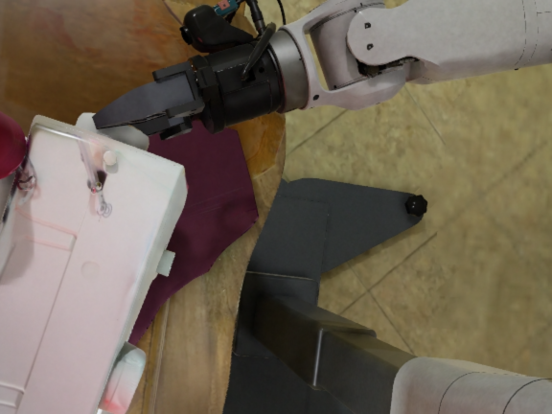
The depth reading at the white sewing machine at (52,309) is 0.442 m.
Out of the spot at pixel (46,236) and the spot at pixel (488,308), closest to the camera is the spot at pixel (46,236).
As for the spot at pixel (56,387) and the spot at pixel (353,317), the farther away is the spot at pixel (353,317).
